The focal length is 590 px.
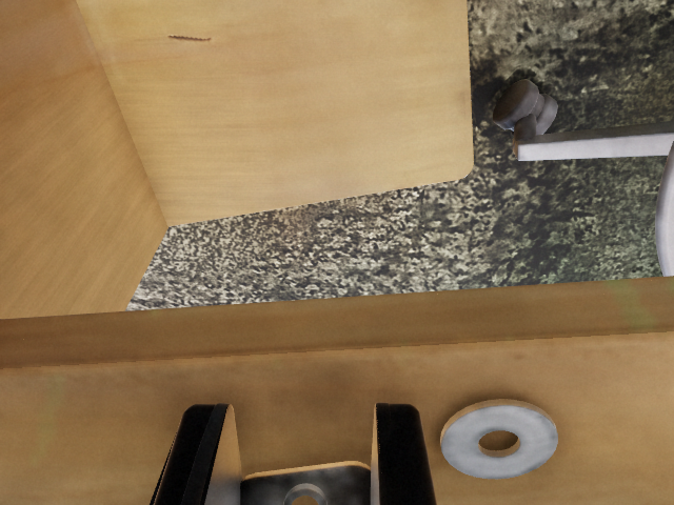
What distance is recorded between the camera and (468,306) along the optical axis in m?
0.098

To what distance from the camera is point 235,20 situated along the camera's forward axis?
0.689 m

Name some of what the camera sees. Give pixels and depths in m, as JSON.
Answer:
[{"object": "grey chair", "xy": [515, 101], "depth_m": 0.709}, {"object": "washer", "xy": [492, 413], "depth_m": 0.095}]

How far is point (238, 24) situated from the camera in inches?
27.21

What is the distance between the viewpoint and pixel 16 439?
4.27 inches

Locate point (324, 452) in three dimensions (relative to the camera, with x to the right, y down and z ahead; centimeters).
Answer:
(-0.2, 3.7, 10.7)

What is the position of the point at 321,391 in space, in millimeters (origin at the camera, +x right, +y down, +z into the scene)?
(-3, 23, 98)

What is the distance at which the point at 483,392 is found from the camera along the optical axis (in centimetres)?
9.6

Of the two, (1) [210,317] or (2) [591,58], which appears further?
(2) [591,58]

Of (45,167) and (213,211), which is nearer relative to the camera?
(45,167)

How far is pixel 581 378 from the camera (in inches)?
3.69

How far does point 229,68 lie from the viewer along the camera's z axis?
720mm

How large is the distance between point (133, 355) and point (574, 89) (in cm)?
76.6

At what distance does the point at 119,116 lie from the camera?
745mm

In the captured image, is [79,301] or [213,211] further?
[213,211]

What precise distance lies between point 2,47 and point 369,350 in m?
0.578

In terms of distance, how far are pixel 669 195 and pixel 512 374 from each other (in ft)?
1.727
